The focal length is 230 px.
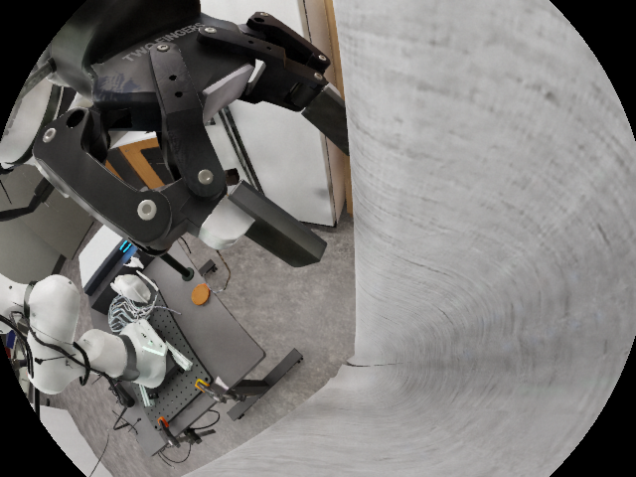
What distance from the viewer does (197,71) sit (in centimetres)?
6.2

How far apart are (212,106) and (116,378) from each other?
0.647 m

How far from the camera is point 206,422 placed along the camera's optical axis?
3.433 ft

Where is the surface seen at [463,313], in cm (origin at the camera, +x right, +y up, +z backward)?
(7.7, -4.0, -10.0)

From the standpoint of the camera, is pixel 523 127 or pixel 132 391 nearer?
pixel 523 127

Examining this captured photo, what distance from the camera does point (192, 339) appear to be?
570 millimetres

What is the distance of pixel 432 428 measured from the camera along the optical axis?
69mm

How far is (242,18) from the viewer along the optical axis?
573 mm

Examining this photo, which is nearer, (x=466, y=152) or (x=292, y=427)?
(x=466, y=152)

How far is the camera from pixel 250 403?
3.451 ft

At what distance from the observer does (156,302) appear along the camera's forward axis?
2.075 ft

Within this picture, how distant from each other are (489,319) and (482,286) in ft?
0.058

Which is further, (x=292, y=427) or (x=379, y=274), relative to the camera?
(x=379, y=274)

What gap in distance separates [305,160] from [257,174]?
1.256ft

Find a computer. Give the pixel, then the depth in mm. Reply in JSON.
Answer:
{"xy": [89, 257], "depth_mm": 631}

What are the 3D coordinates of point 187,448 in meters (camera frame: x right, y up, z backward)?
(-0.911, -1.465, -0.920)

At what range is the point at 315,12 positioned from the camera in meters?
0.632
